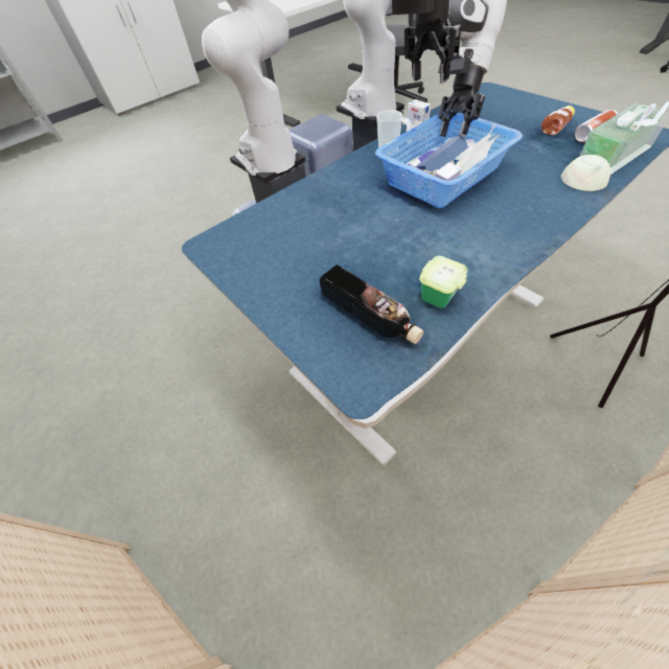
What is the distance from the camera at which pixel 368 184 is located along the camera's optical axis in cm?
110.5

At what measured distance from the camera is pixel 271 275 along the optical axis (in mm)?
897

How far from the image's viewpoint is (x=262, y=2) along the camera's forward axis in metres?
0.891

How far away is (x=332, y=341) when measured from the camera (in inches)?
30.02

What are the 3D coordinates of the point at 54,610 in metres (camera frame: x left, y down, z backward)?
(0.527, 0.521, -0.682)

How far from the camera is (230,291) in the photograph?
875 millimetres

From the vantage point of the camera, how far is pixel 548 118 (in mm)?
1172

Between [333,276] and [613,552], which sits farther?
[613,552]

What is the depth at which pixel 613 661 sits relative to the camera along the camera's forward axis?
50.3 centimetres

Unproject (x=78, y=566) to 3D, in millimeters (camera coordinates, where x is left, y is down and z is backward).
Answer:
(625, 566, -885)

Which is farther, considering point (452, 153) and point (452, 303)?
point (452, 153)

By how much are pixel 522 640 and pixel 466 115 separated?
129.2cm

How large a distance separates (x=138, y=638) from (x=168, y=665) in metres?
0.092

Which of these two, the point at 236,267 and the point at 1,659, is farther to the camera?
the point at 236,267

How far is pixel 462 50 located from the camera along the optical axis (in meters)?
0.938

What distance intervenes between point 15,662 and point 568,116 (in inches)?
71.78

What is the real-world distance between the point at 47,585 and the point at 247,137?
48.49 inches
